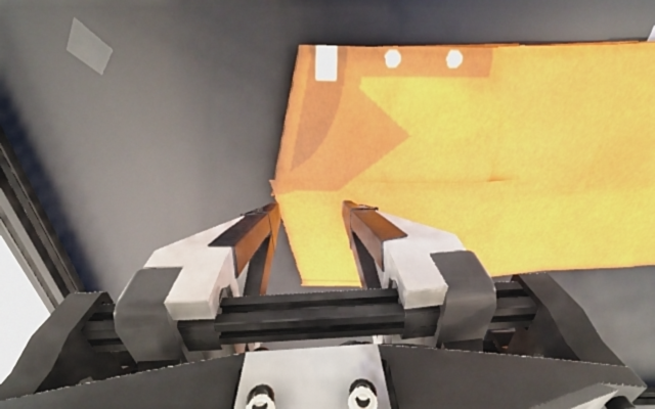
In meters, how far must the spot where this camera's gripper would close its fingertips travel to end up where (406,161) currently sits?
0.072

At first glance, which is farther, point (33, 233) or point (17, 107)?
point (33, 233)

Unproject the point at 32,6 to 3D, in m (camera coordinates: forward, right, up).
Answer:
(0.162, -0.163, 0.109)

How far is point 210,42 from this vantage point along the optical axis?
171 millimetres

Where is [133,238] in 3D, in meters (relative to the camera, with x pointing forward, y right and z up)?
(0.234, -0.155, -0.027)

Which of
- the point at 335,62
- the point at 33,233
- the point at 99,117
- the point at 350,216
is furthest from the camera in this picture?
the point at 33,233

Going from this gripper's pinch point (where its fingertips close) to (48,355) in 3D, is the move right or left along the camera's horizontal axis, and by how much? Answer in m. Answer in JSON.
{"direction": "left", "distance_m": 0.061}

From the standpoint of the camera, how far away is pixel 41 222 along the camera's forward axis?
0.711ft

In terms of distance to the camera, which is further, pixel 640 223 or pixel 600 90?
pixel 640 223

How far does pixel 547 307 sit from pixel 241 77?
18.5cm

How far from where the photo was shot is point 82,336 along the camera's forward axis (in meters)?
0.081

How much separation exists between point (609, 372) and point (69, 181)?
294 mm

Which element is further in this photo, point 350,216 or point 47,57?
point 47,57

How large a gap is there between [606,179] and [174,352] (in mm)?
274

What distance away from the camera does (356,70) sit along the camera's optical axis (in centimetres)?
17.0

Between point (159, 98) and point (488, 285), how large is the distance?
204mm

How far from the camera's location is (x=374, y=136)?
18.5 centimetres

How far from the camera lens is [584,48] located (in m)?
0.168

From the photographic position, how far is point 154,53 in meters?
0.173

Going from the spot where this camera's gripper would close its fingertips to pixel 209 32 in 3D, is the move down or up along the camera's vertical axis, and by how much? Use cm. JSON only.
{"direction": "up", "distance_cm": 10.0}

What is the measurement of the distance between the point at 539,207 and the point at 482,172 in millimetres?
58

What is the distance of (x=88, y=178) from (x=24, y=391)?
0.607 feet

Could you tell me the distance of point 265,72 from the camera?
179 mm

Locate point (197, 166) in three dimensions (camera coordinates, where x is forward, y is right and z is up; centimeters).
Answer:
(20.6, -9.2, 2.7)

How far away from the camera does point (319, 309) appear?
86 mm

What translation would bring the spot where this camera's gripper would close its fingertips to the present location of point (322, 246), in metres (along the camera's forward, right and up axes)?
(0.049, 0.006, -0.030)

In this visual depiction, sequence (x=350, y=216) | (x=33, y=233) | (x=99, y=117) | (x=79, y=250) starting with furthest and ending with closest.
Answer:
(x=79, y=250) → (x=33, y=233) → (x=99, y=117) → (x=350, y=216)
